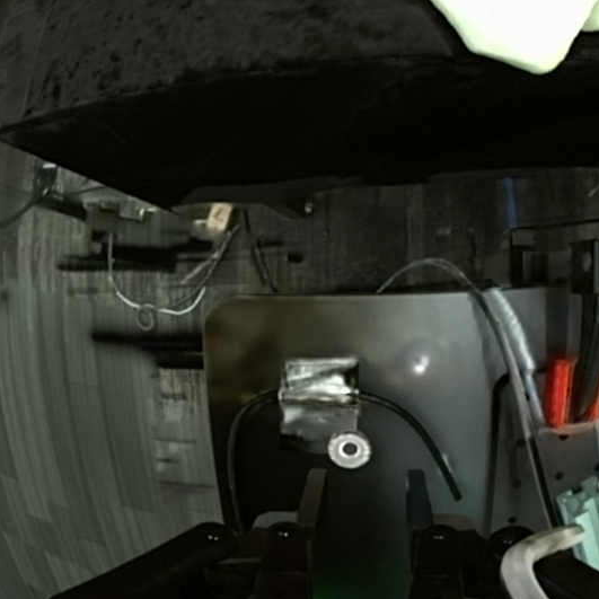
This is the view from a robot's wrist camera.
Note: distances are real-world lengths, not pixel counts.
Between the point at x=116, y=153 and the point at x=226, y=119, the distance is 0.104 metres.
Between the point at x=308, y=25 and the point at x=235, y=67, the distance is 0.040 metres.
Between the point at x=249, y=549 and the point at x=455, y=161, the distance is 0.352 metres.
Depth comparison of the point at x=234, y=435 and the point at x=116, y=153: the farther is the point at x=116, y=153.
